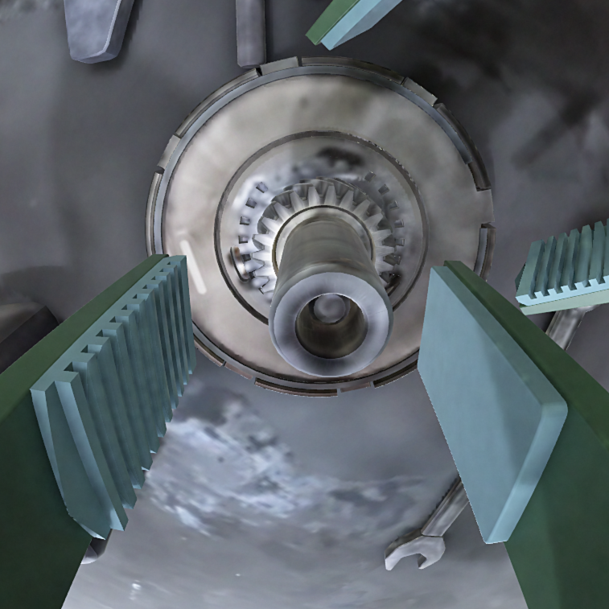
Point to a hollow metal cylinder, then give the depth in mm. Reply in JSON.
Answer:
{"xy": [347, 343], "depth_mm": 87}

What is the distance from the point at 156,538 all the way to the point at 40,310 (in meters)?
0.189

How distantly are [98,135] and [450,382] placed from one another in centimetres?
17.1

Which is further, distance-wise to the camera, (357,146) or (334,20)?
(357,146)

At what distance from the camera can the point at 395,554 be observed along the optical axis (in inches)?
9.93

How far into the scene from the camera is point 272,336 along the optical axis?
0.273 feet

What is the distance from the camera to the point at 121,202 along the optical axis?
170mm

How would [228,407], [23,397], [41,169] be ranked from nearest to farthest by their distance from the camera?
[23,397]
[41,169]
[228,407]

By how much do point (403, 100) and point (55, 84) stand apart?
15.1cm

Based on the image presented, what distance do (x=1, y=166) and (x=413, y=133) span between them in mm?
191

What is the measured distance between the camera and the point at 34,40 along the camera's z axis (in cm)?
13.8

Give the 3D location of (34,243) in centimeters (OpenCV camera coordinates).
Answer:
(-13.4, -2.9, 17.7)

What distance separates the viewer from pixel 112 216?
0.565 ft

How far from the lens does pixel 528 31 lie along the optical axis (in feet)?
0.447

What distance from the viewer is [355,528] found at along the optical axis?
25.1 cm

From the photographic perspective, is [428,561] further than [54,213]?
Yes

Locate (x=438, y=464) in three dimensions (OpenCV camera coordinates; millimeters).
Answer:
(79, 95, 227)

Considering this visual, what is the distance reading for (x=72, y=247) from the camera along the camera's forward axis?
17.8 cm
